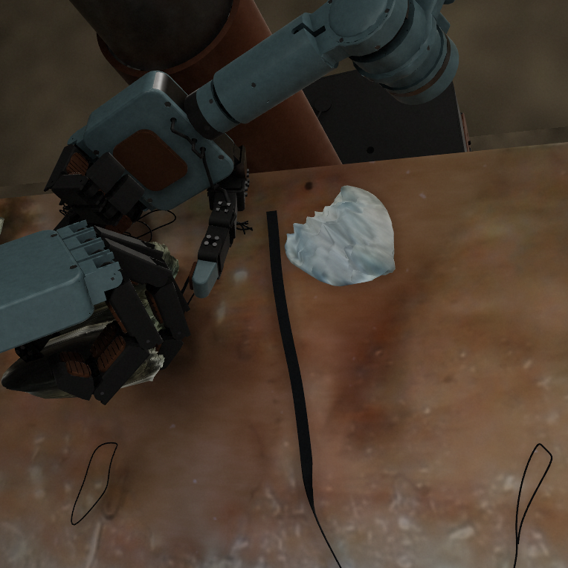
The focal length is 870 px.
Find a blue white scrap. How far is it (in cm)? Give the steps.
Position in the image: (348, 225)
Opposite edges: (309, 274), (387, 213)
Size in the image = sqrt((387 - 309)^2 + (274 - 213)^2) = 99 px
Actual size: about 8.7 cm
Distance from the camera = focal length * actual size / size in the image = 870 * 8.7 / 99 = 76.5 cm
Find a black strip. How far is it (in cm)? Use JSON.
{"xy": [307, 450], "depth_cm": 72.8}
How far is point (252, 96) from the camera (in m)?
0.68
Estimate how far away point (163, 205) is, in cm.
77.7
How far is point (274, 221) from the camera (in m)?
0.81
